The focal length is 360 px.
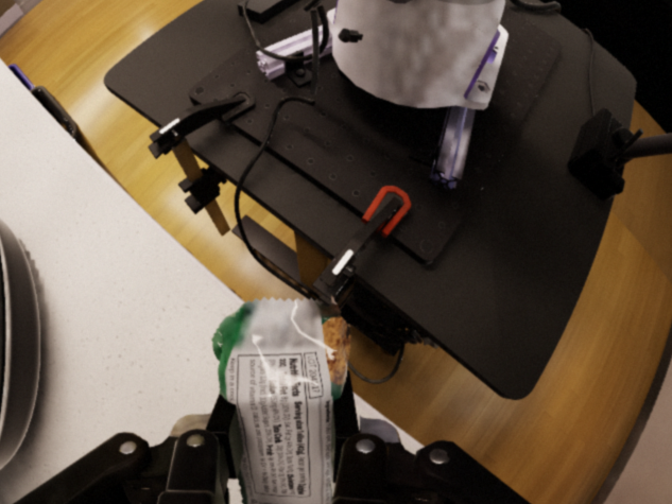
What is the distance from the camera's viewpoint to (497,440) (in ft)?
3.278

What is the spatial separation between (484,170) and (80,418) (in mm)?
419

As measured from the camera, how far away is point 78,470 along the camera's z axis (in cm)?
5.8

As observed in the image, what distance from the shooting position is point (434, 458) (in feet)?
0.247

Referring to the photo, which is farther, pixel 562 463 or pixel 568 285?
pixel 562 463

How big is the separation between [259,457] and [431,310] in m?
0.219

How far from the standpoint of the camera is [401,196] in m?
0.298

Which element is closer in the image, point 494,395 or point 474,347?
point 474,347

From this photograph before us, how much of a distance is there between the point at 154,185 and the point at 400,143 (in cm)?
113.4

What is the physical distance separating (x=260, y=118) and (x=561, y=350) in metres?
1.285

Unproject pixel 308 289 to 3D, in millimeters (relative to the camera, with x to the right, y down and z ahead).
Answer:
(-80, 108, 1029)

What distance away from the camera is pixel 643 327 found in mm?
1145

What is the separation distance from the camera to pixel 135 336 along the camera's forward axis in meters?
0.222

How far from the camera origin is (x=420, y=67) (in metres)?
0.255

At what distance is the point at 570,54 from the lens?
1.409 ft

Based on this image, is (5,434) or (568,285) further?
(568,285)

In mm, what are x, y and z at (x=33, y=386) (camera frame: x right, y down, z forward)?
(-227, 99, 185)
